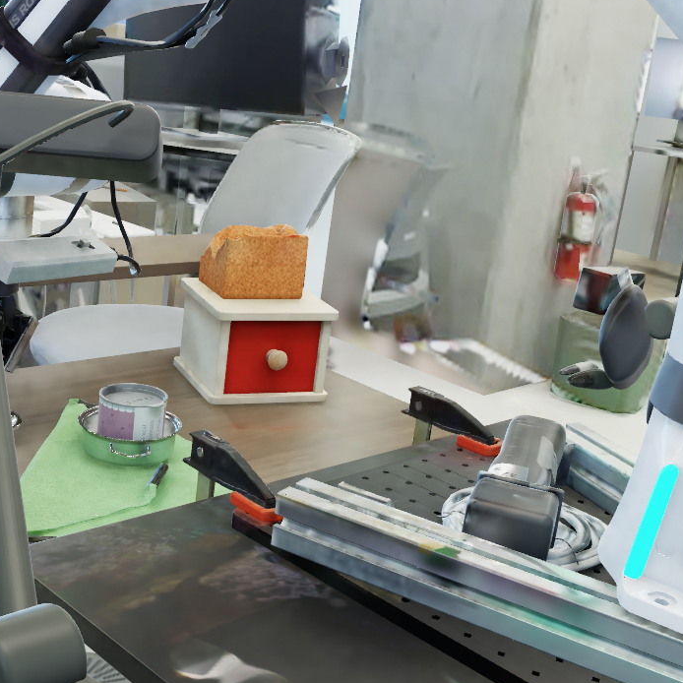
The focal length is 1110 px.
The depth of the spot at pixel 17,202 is nine hundred eighty-four millimetres.
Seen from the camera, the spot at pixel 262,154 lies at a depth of two thousand four hundred seventy-three millimetres.
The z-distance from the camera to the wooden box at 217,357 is one thousand two hundred thirty-nine millimetres.
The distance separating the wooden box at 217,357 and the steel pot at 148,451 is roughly two hundred forty millimetres.
